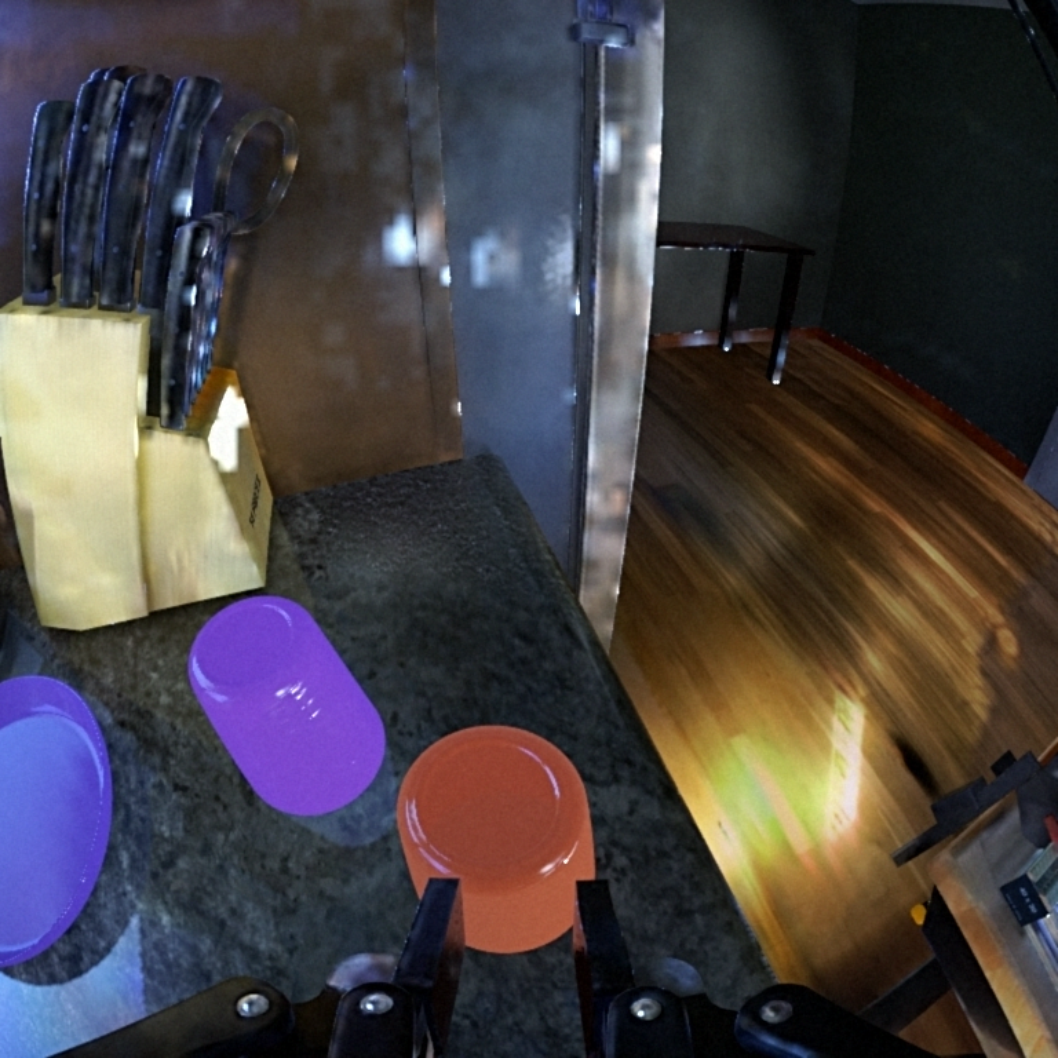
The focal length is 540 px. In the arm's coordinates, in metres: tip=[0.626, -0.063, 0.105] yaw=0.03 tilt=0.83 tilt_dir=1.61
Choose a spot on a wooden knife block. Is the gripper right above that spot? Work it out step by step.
Wooden knife block: at (178, 522)
Going straight down, the gripper lands at: (525, 952)
Offset right in the image ≈ -0.201 m
Offset up in the image ≈ 0.187 m
Image right, in the arm's axes = (cos(yaw), sin(yaw)) = (cos(0.03), sin(0.03)) = (1.000, 0.030)
Image up, in the arm's axes = (-sin(yaw), cos(yaw)) = (-0.030, 1.000)
Move = offset right × image right + offset up × image up = -0.201 × (1.000, 0.030) + 0.187 × (-0.030, 1.000) = (-0.207, 0.181) m
New position = tip + move = (0.626, -0.063) + (-0.207, 0.181) = (0.419, 0.118) m
Length of the move = √((-0.207)² + 0.181²) = 0.275 m
Lined up (within 0.02 m)? 0.275 ≥ 0.02, so no
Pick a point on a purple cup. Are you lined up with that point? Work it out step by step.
Purple cup: at (272, 675)
Going straight down, the gripper lands at: (525, 952)
Offset right in the image ≈ -0.090 m
Offset up in the image ≈ 0.078 m
Image right, in the arm's axes = (cos(yaw), sin(yaw)) = (cos(0.03), sin(0.03)) = (1.000, 0.030)
Image up, in the arm's axes = (-sin(yaw), cos(yaw)) = (-0.030, 1.000)
Move = offset right × image right + offset up × image up = -0.090 × (1.000, 0.030) + 0.078 × (-0.030, 1.000) = (-0.092, 0.075) m
New position = tip + move = (0.626, -0.063) + (-0.092, 0.075) = (0.534, 0.012) m
Length of the move = √((-0.092)² + 0.075²) = 0.119 m
Lined up (within 0.02 m)? 0.119 ≥ 0.02, so no
